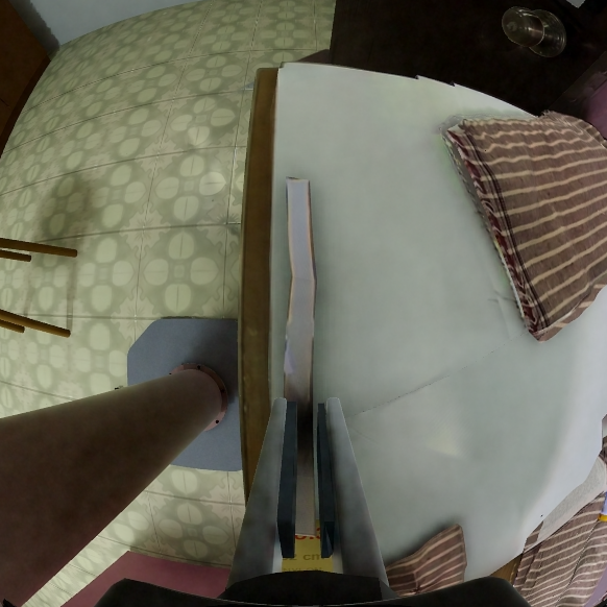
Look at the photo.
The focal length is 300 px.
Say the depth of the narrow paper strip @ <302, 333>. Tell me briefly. Estimated at 100 millimetres.
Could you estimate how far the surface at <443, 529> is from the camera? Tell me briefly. Depth: 112 millimetres.
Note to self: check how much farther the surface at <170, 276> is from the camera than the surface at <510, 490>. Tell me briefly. 774 millimetres, approximately.
